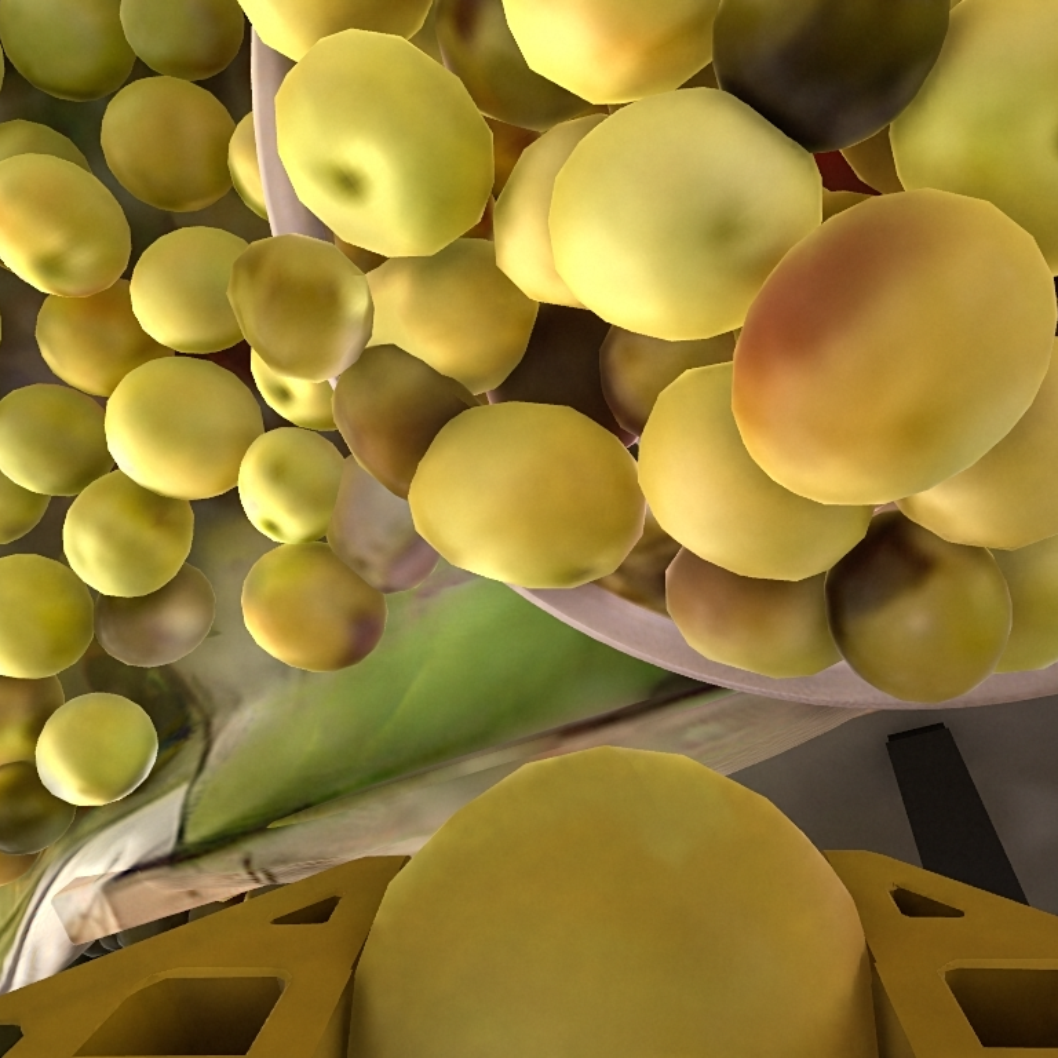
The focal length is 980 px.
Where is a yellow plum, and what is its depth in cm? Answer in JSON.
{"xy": [338, 619], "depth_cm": 28.7}
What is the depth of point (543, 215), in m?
0.173
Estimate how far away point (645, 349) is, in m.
0.194
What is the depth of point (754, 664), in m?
0.197
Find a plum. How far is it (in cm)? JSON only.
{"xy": [701, 161], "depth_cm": 13.8}
